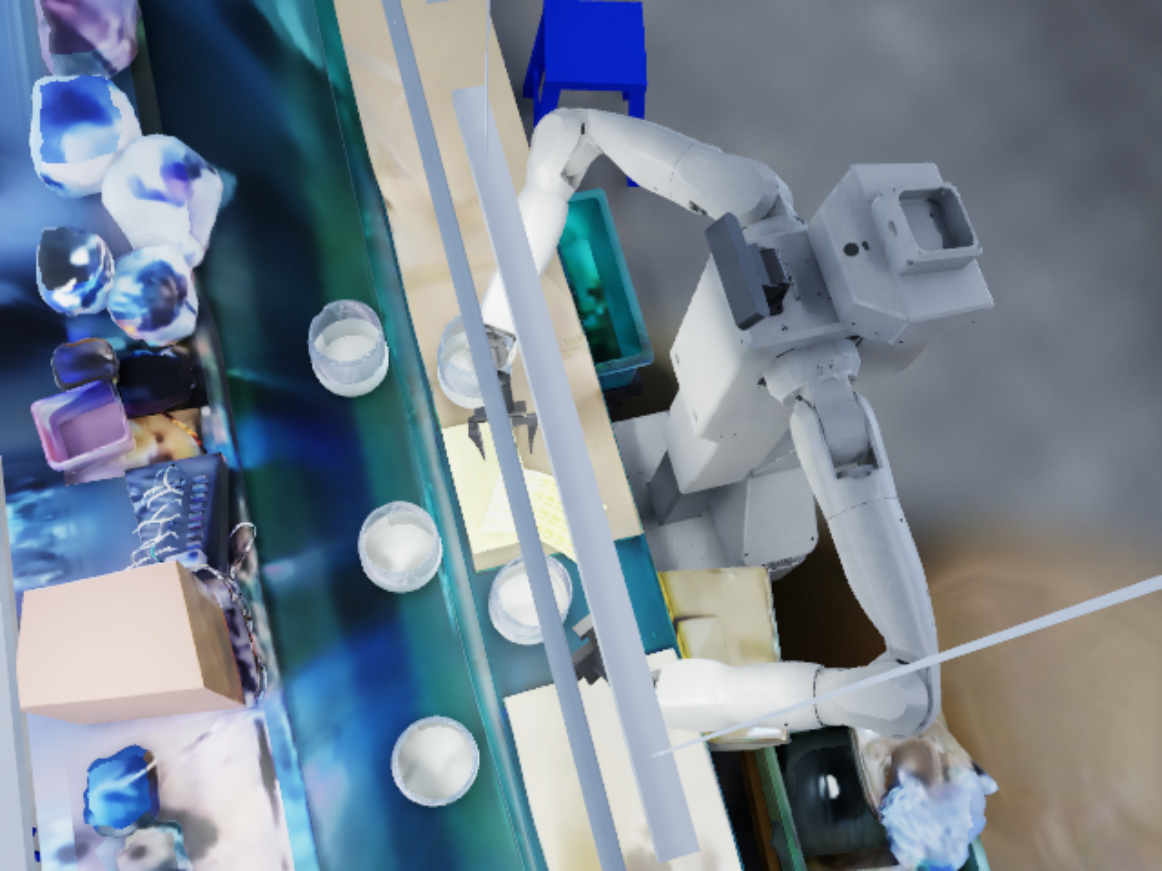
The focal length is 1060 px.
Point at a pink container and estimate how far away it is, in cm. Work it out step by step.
Location: (71, 414)
Edges: (70, 390), (96, 466)
Apparent size = √((96 - 70)² + (466 - 390)²) = 80 px
Real size ≈ 16.6 cm
Depth = focal length · real size / apparent size = 1060 · 16.6 / 80 = 219.9 cm
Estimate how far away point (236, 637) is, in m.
2.16
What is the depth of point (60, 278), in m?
2.19
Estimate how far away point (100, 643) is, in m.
1.81
